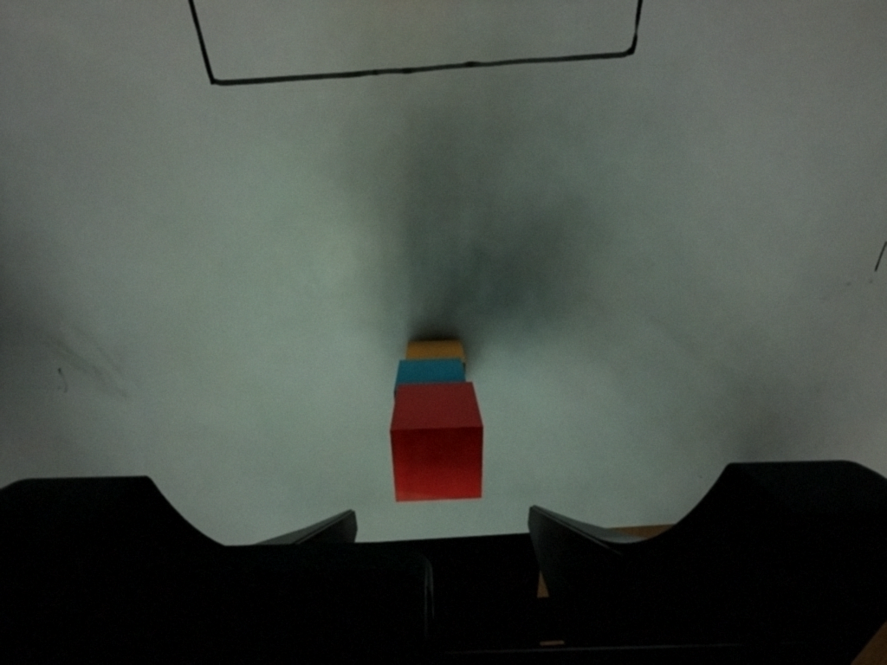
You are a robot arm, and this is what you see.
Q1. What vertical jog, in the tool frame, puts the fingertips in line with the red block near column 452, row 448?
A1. 2.5cm up

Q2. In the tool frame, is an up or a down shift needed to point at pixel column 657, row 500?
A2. Down

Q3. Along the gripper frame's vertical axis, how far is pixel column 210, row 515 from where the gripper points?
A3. 14.5cm down

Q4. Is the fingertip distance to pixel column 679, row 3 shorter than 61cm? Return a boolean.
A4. True

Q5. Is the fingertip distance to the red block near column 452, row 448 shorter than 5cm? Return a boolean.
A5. True

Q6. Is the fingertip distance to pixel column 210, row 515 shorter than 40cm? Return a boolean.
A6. True

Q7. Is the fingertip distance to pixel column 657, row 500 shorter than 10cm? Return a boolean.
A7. False

